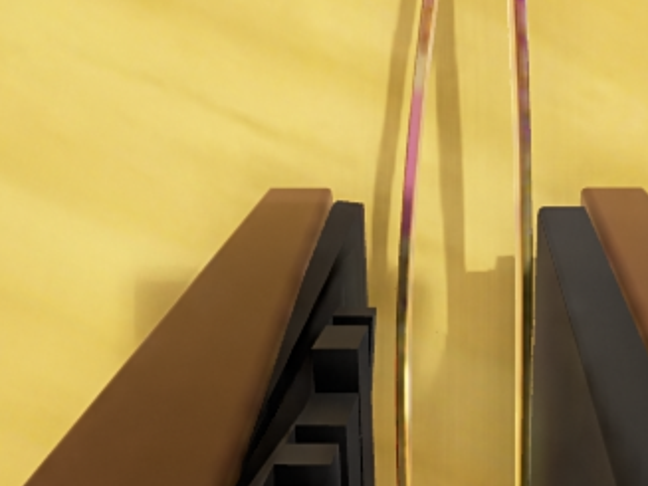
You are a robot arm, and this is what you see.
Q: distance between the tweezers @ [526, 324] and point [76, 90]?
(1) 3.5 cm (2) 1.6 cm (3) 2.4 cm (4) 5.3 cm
(4)
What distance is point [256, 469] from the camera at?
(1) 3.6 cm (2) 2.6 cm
(1)
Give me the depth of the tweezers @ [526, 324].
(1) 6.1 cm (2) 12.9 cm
(1)
